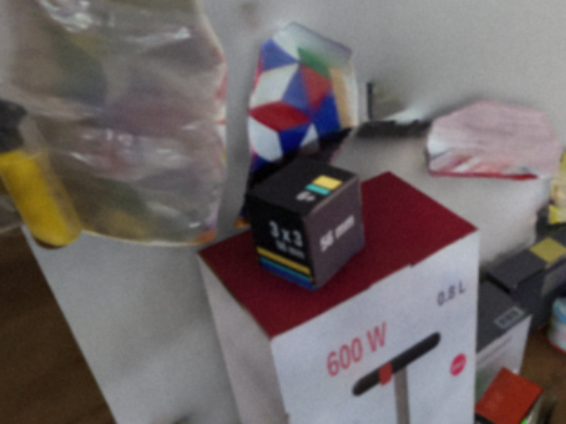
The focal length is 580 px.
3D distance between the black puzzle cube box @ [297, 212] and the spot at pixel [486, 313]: 370 mm.
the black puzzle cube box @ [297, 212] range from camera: 377 mm.
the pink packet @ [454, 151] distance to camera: 563 mm.
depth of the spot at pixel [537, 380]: 722 mm.
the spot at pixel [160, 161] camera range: 390 mm.
